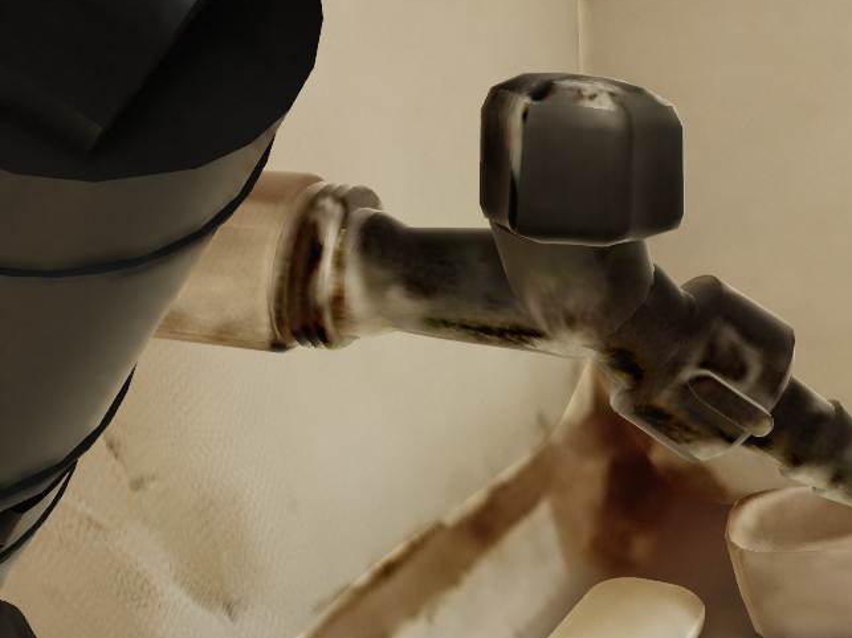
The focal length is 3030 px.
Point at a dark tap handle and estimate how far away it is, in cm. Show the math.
Location: (592, 179)
Edges: (479, 159), (683, 159)
Span in pixels = 683 − 479 = 204 px
Actual span ≈ 3.0 cm
Depth = focal length × actual span / span in pixels = 3030 × 3.0 / 204 = 44.6 cm
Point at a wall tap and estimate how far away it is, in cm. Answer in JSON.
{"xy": [322, 262], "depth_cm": 46.7}
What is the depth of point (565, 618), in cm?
80.2
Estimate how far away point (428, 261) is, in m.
0.464
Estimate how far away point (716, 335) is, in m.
0.456
